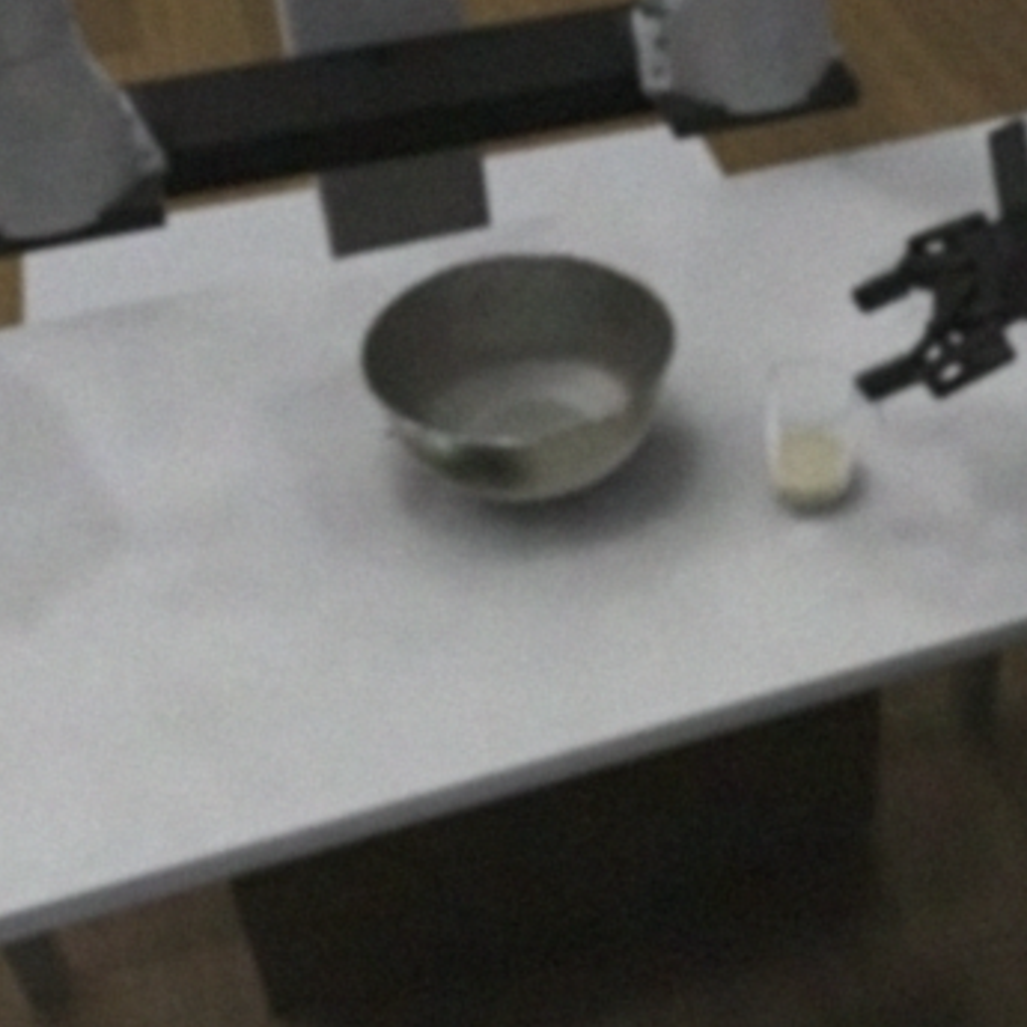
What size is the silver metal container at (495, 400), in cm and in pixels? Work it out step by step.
Real size ≈ 21.3 cm
Edges: (360, 376), (663, 376)
Apparent size = 663 - 360 = 303 px
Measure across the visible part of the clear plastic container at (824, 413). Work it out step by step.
Real size ≈ 9.6 cm
Edges: (824, 363), (824, 503)
Apparent size = 503 - 363 = 140 px
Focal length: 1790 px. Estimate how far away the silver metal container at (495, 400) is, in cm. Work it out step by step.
Depth = focal length × real size / apparent size = 1790 × 21.3 / 303 = 125.8 cm
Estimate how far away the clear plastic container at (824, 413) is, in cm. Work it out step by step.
Depth = focal length × real size / apparent size = 1790 × 9.6 / 140 = 122.7 cm
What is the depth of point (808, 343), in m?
1.376
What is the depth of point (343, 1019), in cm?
176.1
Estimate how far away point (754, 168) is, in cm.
296.0
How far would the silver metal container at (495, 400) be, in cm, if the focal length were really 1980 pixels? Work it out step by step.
Depth = focal length × real size / apparent size = 1980 × 21.3 / 303 = 139.2 cm
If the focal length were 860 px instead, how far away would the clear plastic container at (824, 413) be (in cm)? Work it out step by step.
Depth = focal length × real size / apparent size = 860 × 9.6 / 140 = 59.0 cm
